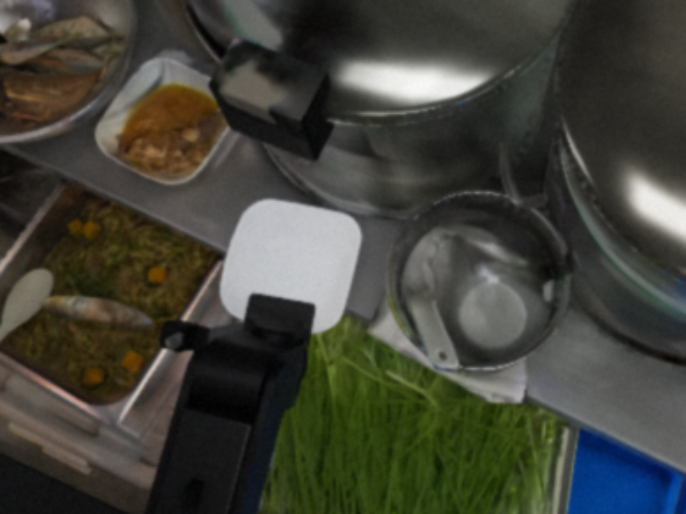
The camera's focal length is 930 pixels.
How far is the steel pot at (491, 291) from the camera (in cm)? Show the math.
Real span ≈ 20.1 cm
Edges: (438, 197), (520, 362)
Span in the image = √((520 - 438)² + (362 - 197)²) = 184 px
Distance from the camera = focal length · real span / span in the image = 930 · 20.1 / 184 = 101.6 cm
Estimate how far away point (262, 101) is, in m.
0.783
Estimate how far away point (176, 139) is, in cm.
115.5
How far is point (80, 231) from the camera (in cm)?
127.5
